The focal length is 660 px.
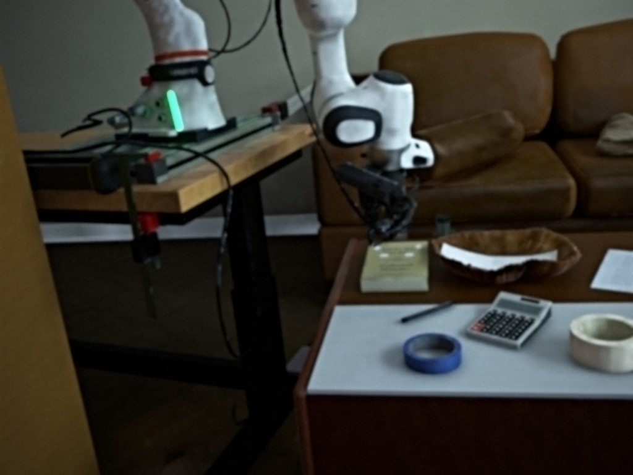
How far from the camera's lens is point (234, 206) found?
1388 mm

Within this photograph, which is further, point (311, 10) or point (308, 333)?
point (308, 333)

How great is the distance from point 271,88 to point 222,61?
0.839ft

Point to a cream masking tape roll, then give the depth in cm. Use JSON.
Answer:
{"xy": [604, 334], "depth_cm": 104.9}

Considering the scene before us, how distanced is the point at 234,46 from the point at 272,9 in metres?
0.239

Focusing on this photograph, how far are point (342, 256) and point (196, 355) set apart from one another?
718 mm

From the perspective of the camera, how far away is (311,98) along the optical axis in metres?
1.316

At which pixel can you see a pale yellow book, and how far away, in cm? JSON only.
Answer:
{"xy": [402, 257], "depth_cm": 143.1}

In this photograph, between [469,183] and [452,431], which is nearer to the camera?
[452,431]

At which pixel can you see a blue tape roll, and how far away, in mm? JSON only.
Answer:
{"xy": [456, 360], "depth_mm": 1018}

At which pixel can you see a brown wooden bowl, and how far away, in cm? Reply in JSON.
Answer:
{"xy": [479, 243], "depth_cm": 148.3}

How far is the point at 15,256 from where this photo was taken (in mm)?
1144

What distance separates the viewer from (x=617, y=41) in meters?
2.304

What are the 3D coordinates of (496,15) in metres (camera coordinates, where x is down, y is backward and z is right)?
(-0.921, -2.728, 0.746)

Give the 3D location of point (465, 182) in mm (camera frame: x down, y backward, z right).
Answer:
(-172, -2044, 463)

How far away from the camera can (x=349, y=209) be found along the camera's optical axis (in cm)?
214.8

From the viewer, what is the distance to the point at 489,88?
2.394 m

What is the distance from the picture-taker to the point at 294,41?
2905 millimetres

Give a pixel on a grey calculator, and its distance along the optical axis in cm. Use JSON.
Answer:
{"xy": [502, 323], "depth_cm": 111.6}

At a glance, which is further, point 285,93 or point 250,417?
point 285,93

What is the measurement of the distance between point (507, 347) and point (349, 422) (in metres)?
0.286

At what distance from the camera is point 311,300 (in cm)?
243.6
